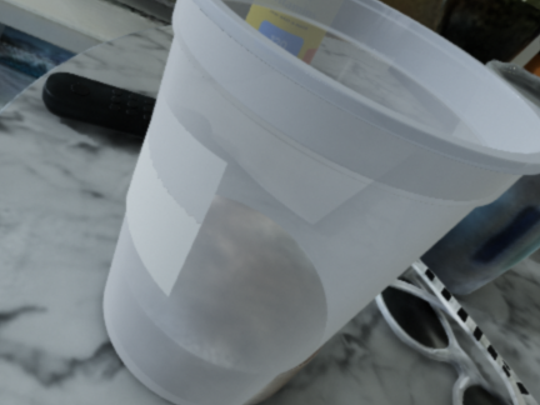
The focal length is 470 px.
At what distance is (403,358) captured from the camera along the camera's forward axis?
25.2 cm

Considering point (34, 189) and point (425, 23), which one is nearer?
point (34, 189)

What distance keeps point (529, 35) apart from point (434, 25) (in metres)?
0.157

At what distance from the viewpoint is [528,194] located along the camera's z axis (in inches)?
10.25

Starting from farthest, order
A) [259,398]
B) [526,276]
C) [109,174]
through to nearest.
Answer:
1. [526,276]
2. [109,174]
3. [259,398]

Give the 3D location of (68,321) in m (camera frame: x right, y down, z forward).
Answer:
(-0.079, 0.047, 0.178)

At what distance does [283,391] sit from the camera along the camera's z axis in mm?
202

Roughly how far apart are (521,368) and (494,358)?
0.063 meters

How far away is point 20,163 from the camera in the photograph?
227 millimetres

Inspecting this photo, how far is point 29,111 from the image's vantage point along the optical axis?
0.260 meters

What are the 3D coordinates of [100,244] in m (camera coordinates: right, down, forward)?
(-0.080, 0.020, 0.214)

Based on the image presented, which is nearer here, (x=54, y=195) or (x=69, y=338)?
(x=69, y=338)

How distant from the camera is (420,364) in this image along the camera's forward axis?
254 millimetres

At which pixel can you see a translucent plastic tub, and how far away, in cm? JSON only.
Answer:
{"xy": [301, 84], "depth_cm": 8.9}

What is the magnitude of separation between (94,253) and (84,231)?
0.013 meters

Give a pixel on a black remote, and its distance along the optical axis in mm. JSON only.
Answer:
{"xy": [131, 116], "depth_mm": 276}

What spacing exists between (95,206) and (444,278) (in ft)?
0.700

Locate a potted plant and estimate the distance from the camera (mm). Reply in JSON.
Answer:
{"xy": [479, 16], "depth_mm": 855}

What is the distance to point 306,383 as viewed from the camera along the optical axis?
0.212 meters

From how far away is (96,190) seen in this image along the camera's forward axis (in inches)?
9.38

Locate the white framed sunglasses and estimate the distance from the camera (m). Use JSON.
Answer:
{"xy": [433, 334], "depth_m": 0.272}
